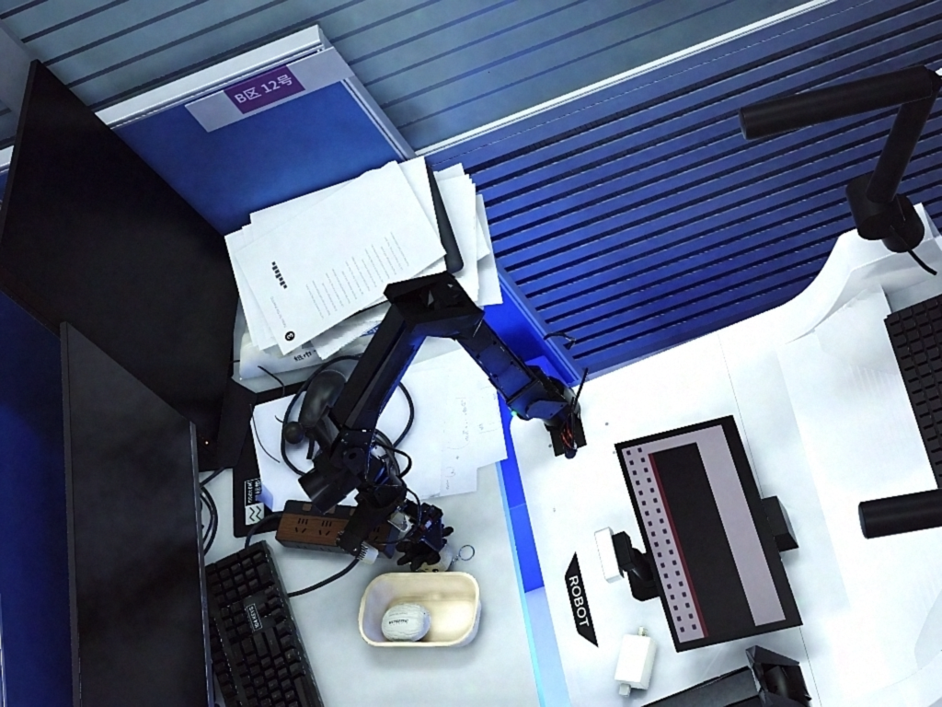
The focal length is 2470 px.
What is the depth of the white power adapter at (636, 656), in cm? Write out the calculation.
Real size ≈ 10.0 cm
Opposite edges: (628, 696), (643, 626)
Apparent size = √((643 − 628)² + (696 − 626)²) = 72 px
Distance = focal length × real size / apparent size = 2470 × 10.0 / 72 = 343.1 cm
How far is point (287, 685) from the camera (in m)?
3.617
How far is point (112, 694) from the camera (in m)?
3.276
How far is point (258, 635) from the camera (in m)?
3.670
